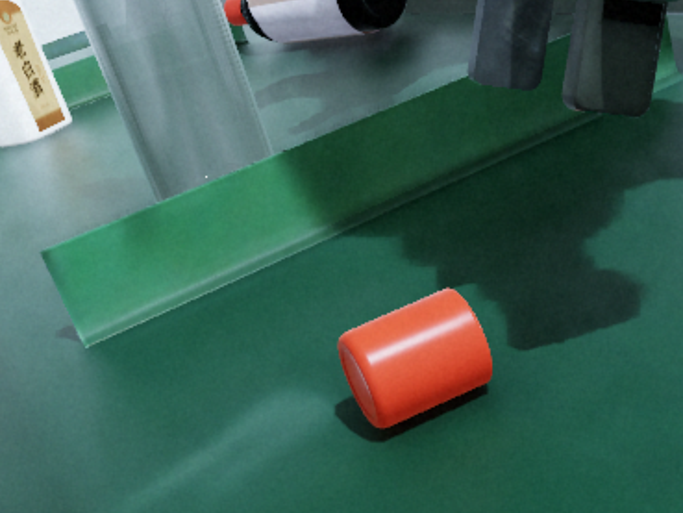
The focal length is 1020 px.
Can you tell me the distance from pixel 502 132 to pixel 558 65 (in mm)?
42

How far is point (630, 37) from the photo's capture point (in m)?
0.244

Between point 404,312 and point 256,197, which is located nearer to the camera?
point 404,312

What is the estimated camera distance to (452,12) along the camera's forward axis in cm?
89.7

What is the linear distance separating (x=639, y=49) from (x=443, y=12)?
686 mm

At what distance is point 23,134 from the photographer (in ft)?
2.987

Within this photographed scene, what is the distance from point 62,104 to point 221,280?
21.71 inches

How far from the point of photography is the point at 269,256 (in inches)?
17.55

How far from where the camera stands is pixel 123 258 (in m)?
0.424

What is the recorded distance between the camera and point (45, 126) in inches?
36.11

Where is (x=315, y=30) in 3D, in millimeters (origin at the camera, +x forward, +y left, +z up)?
(922, 22, 198)

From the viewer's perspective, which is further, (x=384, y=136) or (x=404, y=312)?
(x=384, y=136)

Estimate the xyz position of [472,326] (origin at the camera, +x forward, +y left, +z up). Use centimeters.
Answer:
(27.7, -3.6, -1.9)

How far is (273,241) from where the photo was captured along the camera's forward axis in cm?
44.8

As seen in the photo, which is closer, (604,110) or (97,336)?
(604,110)

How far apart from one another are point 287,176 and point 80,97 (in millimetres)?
641

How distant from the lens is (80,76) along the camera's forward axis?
102.9cm
